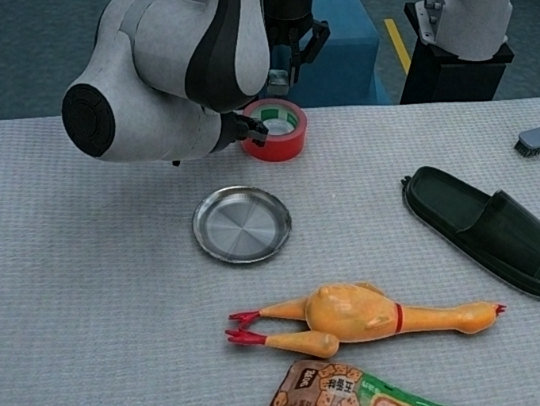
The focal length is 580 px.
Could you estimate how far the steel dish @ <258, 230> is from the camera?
From the look of it, the steel dish @ <258, 230> is 80.6 centimetres from the camera.

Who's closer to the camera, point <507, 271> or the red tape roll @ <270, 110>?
Of point <507, 271> and the red tape roll @ <270, 110>, the shallower in depth is point <507, 271>.

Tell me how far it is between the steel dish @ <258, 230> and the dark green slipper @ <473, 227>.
The distance separating the steel dish @ <258, 230> and the dark green slipper @ <473, 227> is roughly 29.4 centimetres.

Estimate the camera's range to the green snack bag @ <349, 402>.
The distance between the lens and the green snack bag @ <349, 402> is 61.5 centimetres.

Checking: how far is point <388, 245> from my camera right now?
Point <388, 245> sits 80.2 centimetres from the camera.

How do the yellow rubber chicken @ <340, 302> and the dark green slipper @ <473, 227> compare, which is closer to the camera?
In this photo, of the yellow rubber chicken @ <340, 302> and the dark green slipper @ <473, 227>, the one closer to the camera is the yellow rubber chicken.

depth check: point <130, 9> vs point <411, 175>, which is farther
Looking at point <130, 9> and point <411, 175>, the one further back is point <411, 175>.

